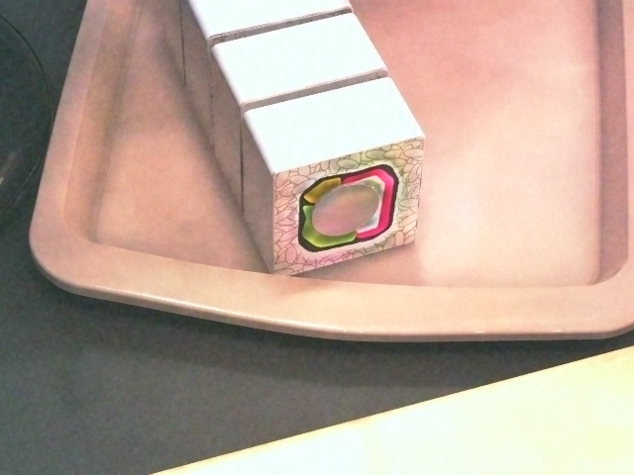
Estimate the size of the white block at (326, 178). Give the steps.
Actual size ≈ 4.5 cm
Edge pixels: (243, 199), (423, 155)
Size in pixels = sqrt((423 - 243)^2 + (199 - 155)^2) = 185 px
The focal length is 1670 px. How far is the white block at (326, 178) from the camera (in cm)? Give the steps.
Depth = focal length * actual size / size in pixels = 1670 * 4.5 / 185 = 40.6 cm
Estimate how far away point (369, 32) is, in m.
0.456
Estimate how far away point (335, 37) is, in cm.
39.6
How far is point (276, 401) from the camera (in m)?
0.375
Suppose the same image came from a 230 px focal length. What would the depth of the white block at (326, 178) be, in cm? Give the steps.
Depth = focal length * actual size / size in pixels = 230 * 4.5 / 185 = 5.6 cm
